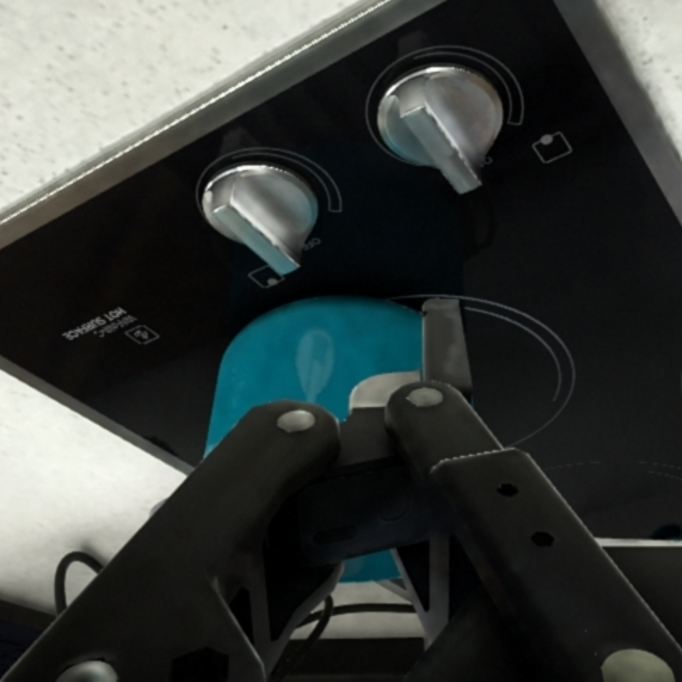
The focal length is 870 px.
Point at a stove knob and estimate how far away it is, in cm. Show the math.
Pixel: (236, 208)
Opposite edges: (216, 173), (307, 236)
Apparent size = √((307 - 216)² + (236 - 173)²) = 111 px
Physical size ≈ 4.0 cm
Depth = focal length · physical size / apparent size = 870 · 4.0 / 111 = 31.4 cm
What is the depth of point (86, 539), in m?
0.540
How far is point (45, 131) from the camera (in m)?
0.297
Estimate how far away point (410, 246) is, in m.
0.338
